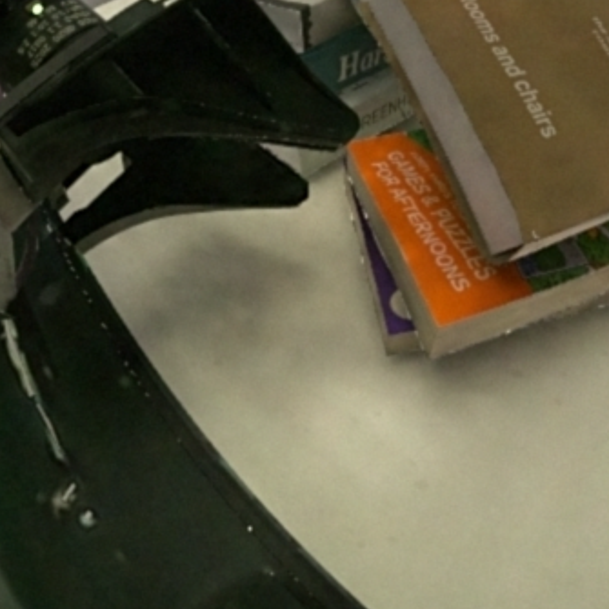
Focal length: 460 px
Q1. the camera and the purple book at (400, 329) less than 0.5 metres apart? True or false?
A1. true

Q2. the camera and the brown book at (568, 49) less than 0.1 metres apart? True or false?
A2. false

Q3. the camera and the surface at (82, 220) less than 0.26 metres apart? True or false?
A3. true

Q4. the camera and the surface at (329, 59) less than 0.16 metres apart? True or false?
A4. false

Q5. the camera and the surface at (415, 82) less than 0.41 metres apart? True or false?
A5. true

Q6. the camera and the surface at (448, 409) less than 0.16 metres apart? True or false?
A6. false

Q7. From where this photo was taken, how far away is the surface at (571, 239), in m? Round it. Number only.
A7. 0.19

